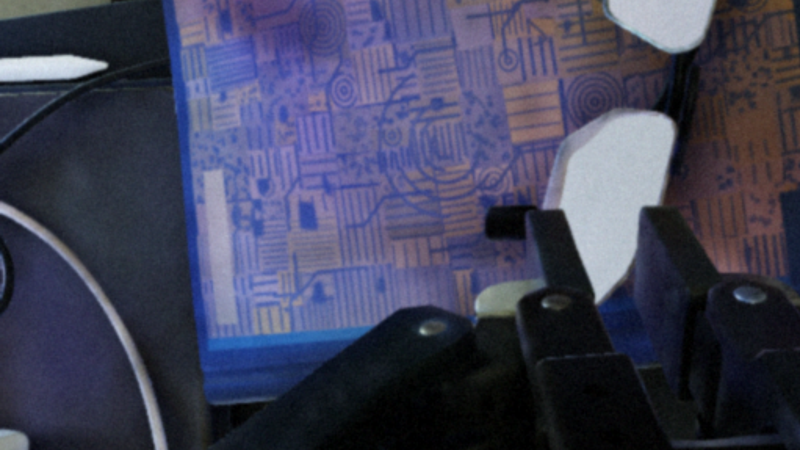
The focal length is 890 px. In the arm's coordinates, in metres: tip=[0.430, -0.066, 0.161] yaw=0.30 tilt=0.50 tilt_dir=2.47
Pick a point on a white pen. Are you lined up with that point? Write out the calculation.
White pen: pixel (18, 68)
Spot straight below the gripper: (630, 246)
Offset right in the image ≈ -0.246 m
Offset up in the image ≈ 0.077 m
Image right, in the arm's axes = (cos(yaw), sin(yaw)) = (cos(0.30), sin(0.30)) = (0.955, 0.296)
Image up, in the arm's axes = (-sin(yaw), cos(yaw)) = (-0.296, 0.955)
Move = offset right × image right + offset up × image up = -0.246 × (0.955, 0.296) + 0.077 × (-0.296, 0.955) = (-0.258, 0.001) m
Goal = tip + move = (0.430, -0.066) + (-0.258, 0.001) = (0.172, -0.065) m
Length of the move = √((-0.258)² + 0.001²) = 0.258 m
Lined up (within 0.02 m)? 0.258 ≥ 0.02, so no
